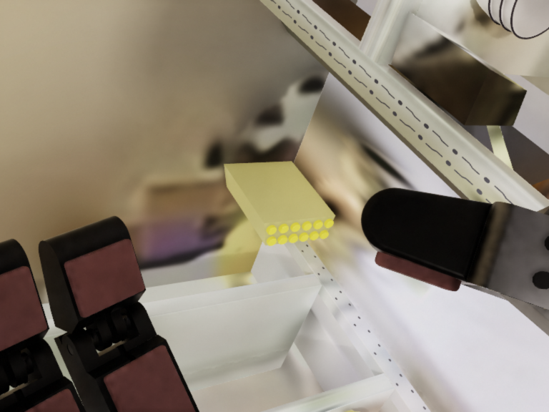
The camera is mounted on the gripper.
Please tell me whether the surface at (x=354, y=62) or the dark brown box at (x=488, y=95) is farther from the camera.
the surface at (x=354, y=62)
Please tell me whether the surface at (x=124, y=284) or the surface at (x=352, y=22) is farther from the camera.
the surface at (x=352, y=22)
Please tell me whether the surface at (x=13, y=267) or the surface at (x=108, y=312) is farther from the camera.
the surface at (x=108, y=312)
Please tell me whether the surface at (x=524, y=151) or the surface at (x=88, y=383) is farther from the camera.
the surface at (x=524, y=151)
